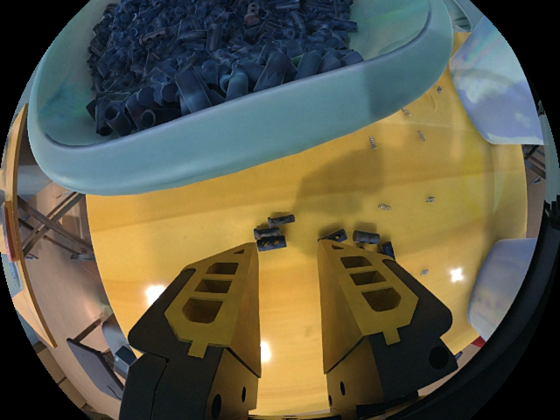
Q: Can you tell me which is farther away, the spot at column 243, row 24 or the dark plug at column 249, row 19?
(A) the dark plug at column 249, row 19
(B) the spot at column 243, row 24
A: (B) the spot at column 243, row 24
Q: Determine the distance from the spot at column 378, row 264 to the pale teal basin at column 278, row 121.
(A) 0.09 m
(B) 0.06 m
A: (B) 0.06 m
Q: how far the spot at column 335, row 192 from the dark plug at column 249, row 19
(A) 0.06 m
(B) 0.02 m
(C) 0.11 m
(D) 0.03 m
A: (C) 0.11 m
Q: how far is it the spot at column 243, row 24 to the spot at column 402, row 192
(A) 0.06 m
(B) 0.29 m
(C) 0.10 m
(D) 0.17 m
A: (D) 0.17 m
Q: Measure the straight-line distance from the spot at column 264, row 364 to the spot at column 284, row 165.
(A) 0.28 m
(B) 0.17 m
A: (B) 0.17 m
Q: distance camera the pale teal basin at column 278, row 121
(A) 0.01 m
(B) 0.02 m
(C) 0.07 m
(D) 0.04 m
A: (D) 0.04 m
